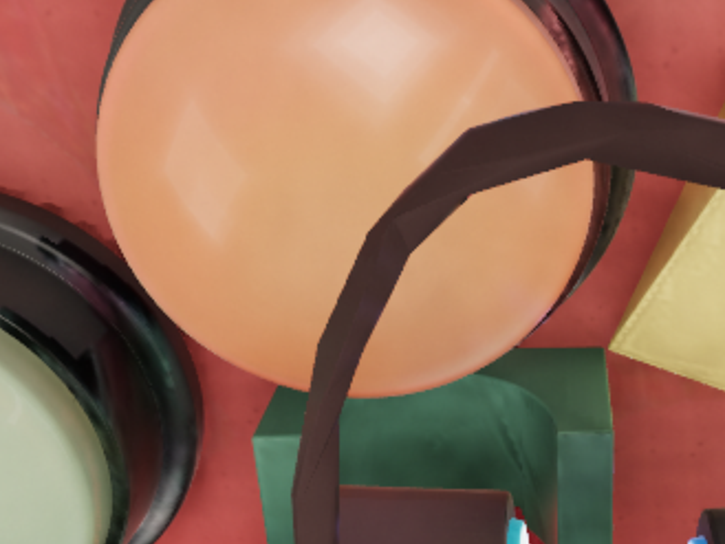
The distance between the lens and the point at x=137, y=509 is 187 millimetres.
Checking the point at x=430, y=45 against the point at x=113, y=355, the farther from the camera turns out to be the point at x=113, y=355.
In the real scene, the point at x=430, y=45 and the point at x=67, y=98 are separated by 79 millimetres, point to point.
The image puts the point at x=67, y=98 at a depth of 180 millimetres.
In the real scene, the point at x=113, y=355 and the point at x=296, y=379 are separated by 40 millimetres, point to point.
